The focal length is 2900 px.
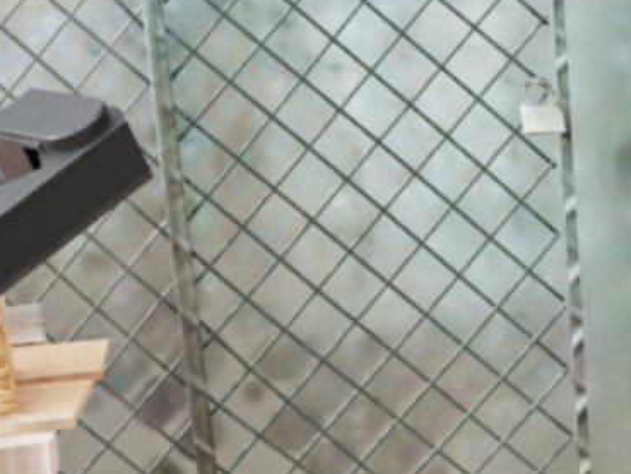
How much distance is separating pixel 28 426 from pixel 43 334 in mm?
385

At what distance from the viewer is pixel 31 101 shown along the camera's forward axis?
10.402 feet

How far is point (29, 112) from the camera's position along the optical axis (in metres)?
3.148

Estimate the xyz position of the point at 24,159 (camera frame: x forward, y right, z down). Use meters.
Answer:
(3.134, -0.315, -0.083)

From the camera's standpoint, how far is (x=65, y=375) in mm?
3523

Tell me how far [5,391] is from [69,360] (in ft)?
0.757

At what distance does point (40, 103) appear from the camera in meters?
3.157

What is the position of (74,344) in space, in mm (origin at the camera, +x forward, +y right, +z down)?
(3651, -304, 136)

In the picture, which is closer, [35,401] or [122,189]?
[122,189]

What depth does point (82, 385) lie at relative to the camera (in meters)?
3.467

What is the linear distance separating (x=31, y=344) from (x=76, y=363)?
0.134m

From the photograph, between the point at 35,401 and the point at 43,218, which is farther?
the point at 35,401

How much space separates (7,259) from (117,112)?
212mm

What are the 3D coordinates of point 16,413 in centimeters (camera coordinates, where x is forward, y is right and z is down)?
(337.6, -34.9, 20.5)

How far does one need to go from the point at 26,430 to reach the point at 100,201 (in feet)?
1.264

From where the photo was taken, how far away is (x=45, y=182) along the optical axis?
303.2 cm

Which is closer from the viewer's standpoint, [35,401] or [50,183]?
[50,183]

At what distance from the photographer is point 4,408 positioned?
3359 millimetres

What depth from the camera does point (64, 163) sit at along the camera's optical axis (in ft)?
10.001

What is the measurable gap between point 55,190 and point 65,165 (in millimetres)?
30

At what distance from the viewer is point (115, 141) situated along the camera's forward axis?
3077mm
